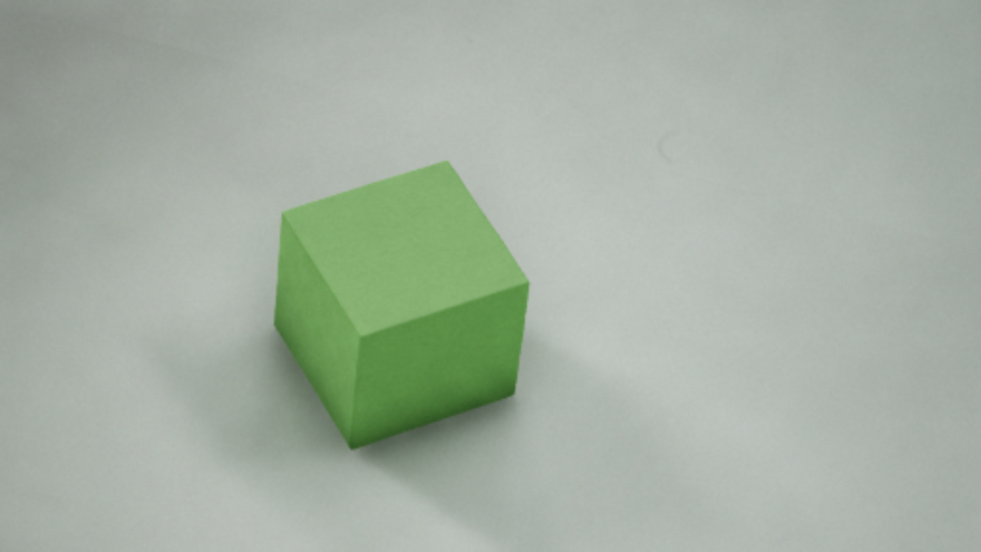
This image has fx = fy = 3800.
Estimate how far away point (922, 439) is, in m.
0.721
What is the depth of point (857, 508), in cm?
70.8
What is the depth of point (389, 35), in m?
0.783
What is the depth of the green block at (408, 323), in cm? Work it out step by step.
Actual size ~ 4.6 cm
Edges: (362, 186), (441, 419)
Size in the image = sqrt((441 - 362)**2 + (419 - 186)**2) = 246 px
Depth = focal length * actual size / size in the image = 3800 * 4.6 / 246 = 71.1 cm
